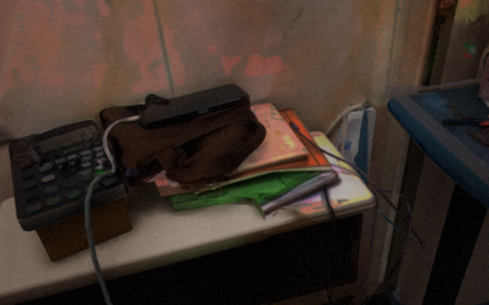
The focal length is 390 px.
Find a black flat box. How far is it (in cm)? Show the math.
Pixel: (233, 99)
Opposite edges: (142, 120), (249, 93)
Span in the image = √((249 − 142)² + (120 − 93)²) = 110 px
Physical span ≈ 17.3 cm
Distance = focal length × physical span ÷ span in the image = 390 × 17.3 ÷ 110 = 61.3 cm
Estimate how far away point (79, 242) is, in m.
0.546
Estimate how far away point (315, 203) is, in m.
0.593
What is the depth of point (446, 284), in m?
0.762
